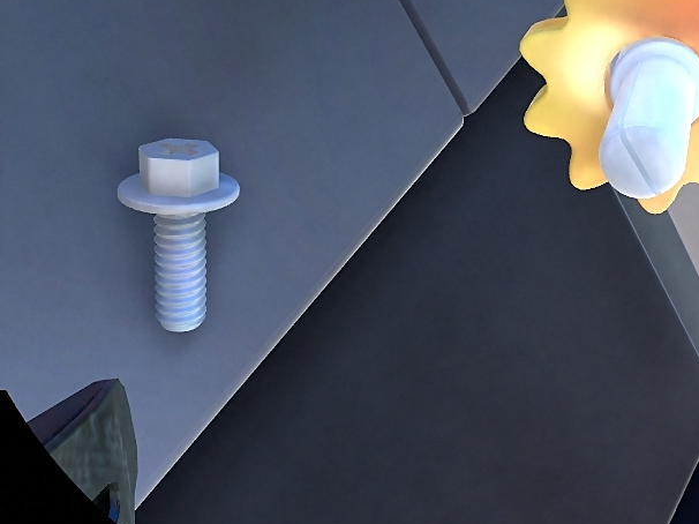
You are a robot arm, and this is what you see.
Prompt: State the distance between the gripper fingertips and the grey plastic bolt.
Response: Approximately 157 mm.

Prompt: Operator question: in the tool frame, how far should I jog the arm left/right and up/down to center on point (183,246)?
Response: 74 mm to the left, 58 mm down.

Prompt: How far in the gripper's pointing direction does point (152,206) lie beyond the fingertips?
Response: Approximately 129 mm.

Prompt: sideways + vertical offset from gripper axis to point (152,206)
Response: 78 mm to the left, 41 mm down.

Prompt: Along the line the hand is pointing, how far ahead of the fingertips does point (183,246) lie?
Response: Approximately 136 mm.

